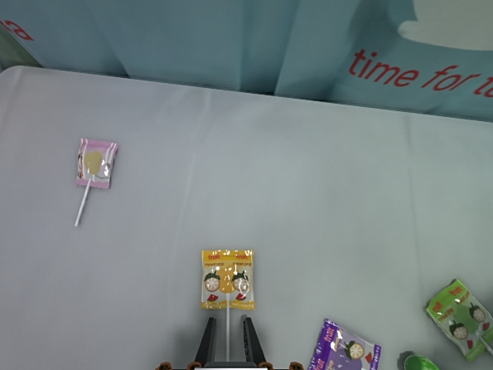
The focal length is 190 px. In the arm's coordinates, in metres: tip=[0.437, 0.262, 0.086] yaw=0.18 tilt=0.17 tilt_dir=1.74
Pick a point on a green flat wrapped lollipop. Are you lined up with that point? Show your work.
Green flat wrapped lollipop: at (447, 310)
Going straight down, the gripper lands at: (229, 324)
Offset right in the image ≈ 0.228 m
Offset up in the image ≈ 0.014 m
Image right, in the arm's axes = (cos(yaw), sin(yaw)) = (cos(0.18), sin(0.18)) = (0.984, 0.179)
Image up, in the arm's axes = (-sin(yaw), cos(yaw)) = (-0.179, 0.984)
Move = offset right × image right + offset up × image up = 0.228 × (0.984, 0.179) + 0.014 × (-0.179, 0.984) = (0.222, 0.055) m
Target = tip + move = (0.437, 0.262) + (0.222, 0.055) = (0.659, 0.317) m
Length of the move = √(0.222² + 0.055²) = 0.229 m
Lined up (within 0.02 m)? 0.229 ≥ 0.02, so no
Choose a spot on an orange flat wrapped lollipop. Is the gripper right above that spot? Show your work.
Orange flat wrapped lollipop: at (227, 272)
Going straight down, the gripper lands at: (229, 324)
Offset right in the image ≈ -0.003 m
Offset up in the image ≈ 0.052 m
Image right, in the arm's axes = (cos(yaw), sin(yaw)) = (cos(0.18), sin(0.18)) = (0.984, 0.179)
Image up, in the arm's axes = (-sin(yaw), cos(yaw)) = (-0.179, 0.984)
Move = offset right × image right + offset up × image up = -0.003 × (0.984, 0.179) + 0.052 × (-0.179, 0.984) = (-0.012, 0.051) m
Target = tip + move = (0.437, 0.262) + (-0.012, 0.051) = (0.425, 0.313) m
Length of the move = √((-0.012)² + 0.051²) = 0.052 m
Lined up (within 0.02 m)? 0.052 ≥ 0.02, so no
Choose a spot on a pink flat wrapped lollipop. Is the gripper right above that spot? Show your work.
Pink flat wrapped lollipop: at (96, 164)
Going straight down, the gripper lands at: (229, 324)
Offset right in the image ≈ -0.163 m
Offset up in the image ≈ 0.178 m
Image right, in the arm's axes = (cos(yaw), sin(yaw)) = (cos(0.18), sin(0.18)) = (0.984, 0.179)
Image up, in the arm's axes = (-sin(yaw), cos(yaw)) = (-0.179, 0.984)
Move = offset right × image right + offset up × image up = -0.163 × (0.984, 0.179) + 0.178 × (-0.179, 0.984) = (-0.192, 0.146) m
Target = tip + move = (0.437, 0.262) + (-0.192, 0.146) = (0.245, 0.408) m
Length of the move = √((-0.192)² + 0.146²) = 0.241 m
Lined up (within 0.02 m)? 0.241 ≥ 0.02, so no
